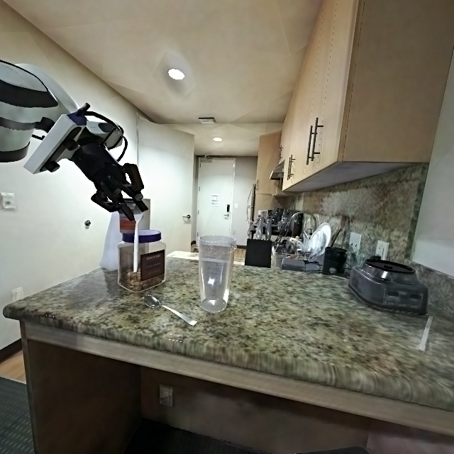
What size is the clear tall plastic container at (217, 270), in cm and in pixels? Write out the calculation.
Actual span ~ 20.5 cm
Edges: (216, 234), (216, 312)
Span in pixels = 312 - 234 = 78 px
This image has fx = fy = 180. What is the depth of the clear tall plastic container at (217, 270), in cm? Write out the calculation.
Distance from the camera = focal length * actual span / span in pixels = 180 * 20.5 / 78 = 47.3 cm
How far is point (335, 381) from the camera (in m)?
0.318
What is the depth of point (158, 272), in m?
0.580
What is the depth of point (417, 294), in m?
0.493
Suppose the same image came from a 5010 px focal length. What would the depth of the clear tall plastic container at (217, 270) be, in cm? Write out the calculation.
Distance from the camera = focal length * actual span / span in pixels = 5010 * 20.5 / 78 = 1316.7 cm
